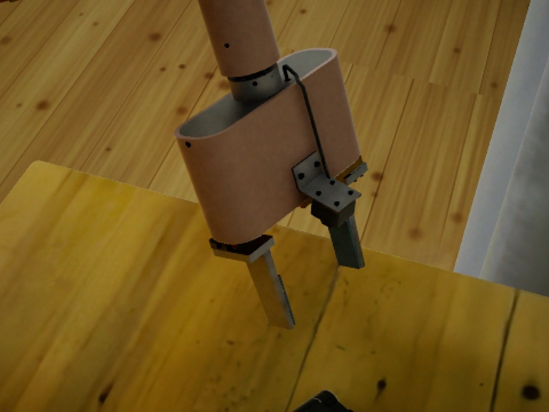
Tell me the distance from the camera to the spot at pixel column 207, row 263.
Around 3.3 ft

The spot at pixel column 479, row 317 vs the spot at pixel column 193, row 61, which is nearer the lens?
The spot at pixel column 479, row 317

How far does the spot at pixel column 102, row 92 lie from the point of view of this shot?
Around 6.9 ft

Is the spot at pixel column 348, row 84 more than 10 ft from where the picture was taken? Answer yes or no.
No

how far between the spot at pixel column 193, row 61 and the spot at pixel column 102, row 92
Around 0.7 ft

What's the camera depth reading for the spot at pixel column 495, row 7?
Around 8.1 ft

How far does the camera sit from the spot at pixel column 463, row 181?
Around 6.6 ft

